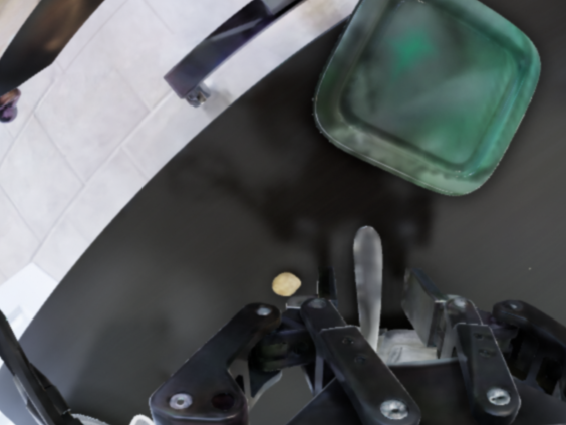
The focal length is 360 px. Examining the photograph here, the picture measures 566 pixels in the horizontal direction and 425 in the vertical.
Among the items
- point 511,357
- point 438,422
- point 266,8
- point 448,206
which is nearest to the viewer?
point 438,422

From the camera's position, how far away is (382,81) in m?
0.145

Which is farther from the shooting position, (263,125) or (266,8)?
(266,8)

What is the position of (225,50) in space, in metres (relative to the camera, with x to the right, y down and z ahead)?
(-0.130, -0.351, 0.718)

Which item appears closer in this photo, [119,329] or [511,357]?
[511,357]

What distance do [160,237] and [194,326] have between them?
0.055 meters

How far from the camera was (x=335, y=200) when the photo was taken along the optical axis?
6.52 inches

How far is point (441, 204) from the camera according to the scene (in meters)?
0.162

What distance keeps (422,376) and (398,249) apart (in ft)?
0.311

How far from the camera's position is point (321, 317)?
110 millimetres

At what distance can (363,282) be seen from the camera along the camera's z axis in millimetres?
167

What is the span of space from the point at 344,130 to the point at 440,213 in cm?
6.4

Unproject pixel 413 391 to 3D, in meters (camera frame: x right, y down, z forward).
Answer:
(0.032, 0.044, 0.076)

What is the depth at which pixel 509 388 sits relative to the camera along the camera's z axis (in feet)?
0.210

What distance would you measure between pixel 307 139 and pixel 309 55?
0.124ft

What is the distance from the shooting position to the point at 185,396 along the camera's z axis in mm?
74

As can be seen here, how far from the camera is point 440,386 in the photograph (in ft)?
0.252

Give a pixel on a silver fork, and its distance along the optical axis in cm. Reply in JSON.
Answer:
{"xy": [372, 268], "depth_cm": 16.6}
